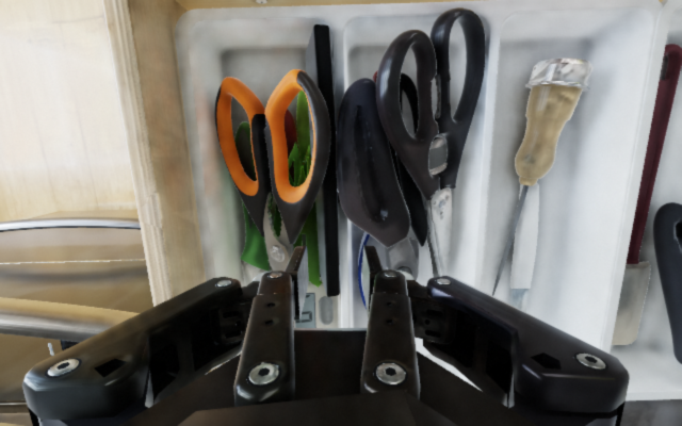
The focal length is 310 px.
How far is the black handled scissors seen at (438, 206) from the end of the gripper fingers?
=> About 9.5cm
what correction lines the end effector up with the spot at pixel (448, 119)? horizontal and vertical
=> 6.9cm to the right, 7.7cm up
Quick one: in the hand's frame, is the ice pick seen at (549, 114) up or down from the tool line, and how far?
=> 8.2cm up
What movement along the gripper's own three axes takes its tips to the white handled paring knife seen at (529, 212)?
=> 15.0cm to the right, 1.1cm up, 8.0cm forward
